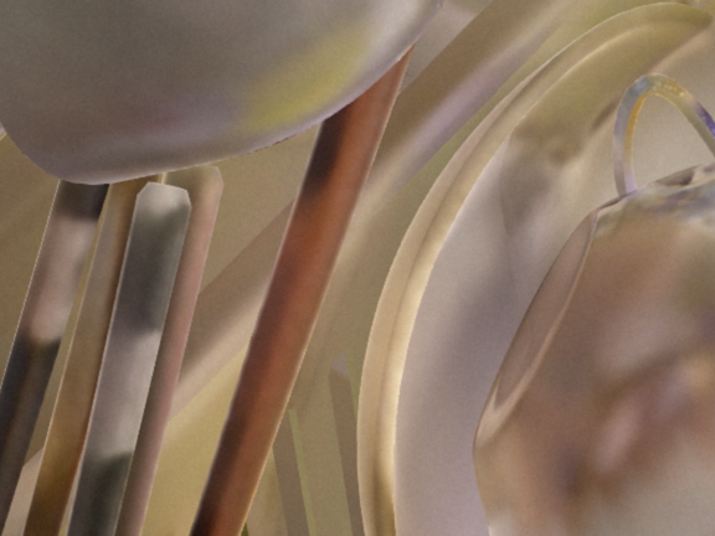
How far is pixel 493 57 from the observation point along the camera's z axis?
2.094 feet

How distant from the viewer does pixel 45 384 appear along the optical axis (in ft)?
1.715

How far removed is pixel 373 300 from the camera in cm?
63.0

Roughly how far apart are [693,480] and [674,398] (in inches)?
0.61

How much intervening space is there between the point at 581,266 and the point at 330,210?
0.444 ft

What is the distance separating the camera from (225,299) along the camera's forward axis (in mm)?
599

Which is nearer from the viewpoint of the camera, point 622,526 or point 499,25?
point 622,526

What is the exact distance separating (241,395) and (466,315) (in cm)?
14.9

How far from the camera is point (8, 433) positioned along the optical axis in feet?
1.711

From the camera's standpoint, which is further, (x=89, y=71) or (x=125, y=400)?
(x=125, y=400)

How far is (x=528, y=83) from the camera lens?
61.0 centimetres

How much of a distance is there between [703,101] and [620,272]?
0.297ft

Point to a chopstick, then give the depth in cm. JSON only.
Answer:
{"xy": [63, 233], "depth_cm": 51.8}

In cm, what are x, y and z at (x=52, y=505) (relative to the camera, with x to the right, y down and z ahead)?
(-5.1, 4.0, 53.4)

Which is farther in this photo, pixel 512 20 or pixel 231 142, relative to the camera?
pixel 512 20

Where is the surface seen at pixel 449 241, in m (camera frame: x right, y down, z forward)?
(0.018, -0.005, 0.635)

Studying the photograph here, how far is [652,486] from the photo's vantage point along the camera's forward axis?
58.6 cm

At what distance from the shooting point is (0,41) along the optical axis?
0.318 meters
